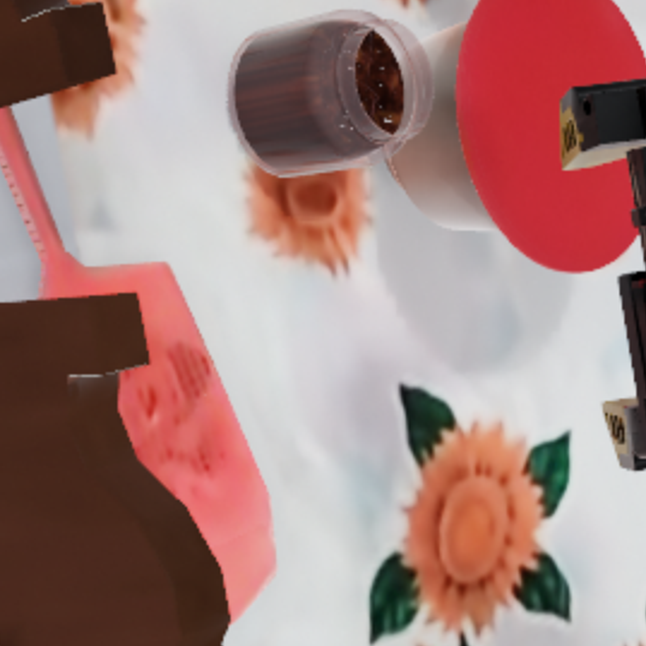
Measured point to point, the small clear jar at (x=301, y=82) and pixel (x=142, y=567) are 42 cm apart.
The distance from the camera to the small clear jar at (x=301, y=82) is 155 cm.
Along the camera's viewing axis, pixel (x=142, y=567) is 117 cm out.
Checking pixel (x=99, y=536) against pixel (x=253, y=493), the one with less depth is pixel (x=99, y=536).
